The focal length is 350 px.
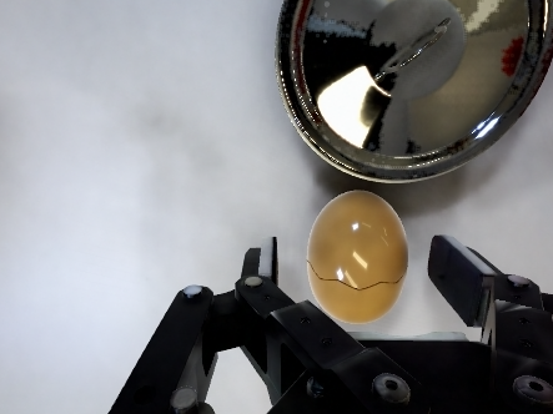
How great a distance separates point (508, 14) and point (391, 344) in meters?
0.123

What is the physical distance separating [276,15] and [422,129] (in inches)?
3.06

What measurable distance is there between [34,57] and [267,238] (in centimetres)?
13.4

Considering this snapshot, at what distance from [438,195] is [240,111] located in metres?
0.106

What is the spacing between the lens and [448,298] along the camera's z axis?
141 millimetres

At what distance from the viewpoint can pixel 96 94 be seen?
0.163m

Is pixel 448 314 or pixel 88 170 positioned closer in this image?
pixel 88 170

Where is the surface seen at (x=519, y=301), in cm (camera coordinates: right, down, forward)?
(7.0, 2.7, 10.4)

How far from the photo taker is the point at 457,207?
180mm

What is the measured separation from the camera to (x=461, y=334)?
9.3cm

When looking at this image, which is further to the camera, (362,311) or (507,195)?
(507,195)

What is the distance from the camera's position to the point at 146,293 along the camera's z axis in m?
0.198

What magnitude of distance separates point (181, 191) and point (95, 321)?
0.100 metres

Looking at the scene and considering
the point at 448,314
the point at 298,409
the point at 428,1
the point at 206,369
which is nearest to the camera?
the point at 298,409

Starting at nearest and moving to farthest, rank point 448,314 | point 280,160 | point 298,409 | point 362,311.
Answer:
point 298,409
point 362,311
point 280,160
point 448,314

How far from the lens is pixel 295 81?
135mm

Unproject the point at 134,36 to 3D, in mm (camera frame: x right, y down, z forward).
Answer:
(-63, -75, 155)

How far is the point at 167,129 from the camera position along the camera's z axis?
0.168 meters

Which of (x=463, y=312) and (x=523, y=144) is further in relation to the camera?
(x=523, y=144)

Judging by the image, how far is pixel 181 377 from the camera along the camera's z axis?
0.078m

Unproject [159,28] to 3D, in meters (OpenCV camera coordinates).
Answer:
(-0.051, -0.078, 0.154)

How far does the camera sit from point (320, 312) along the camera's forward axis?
0.091 m

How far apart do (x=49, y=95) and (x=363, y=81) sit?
0.468 ft
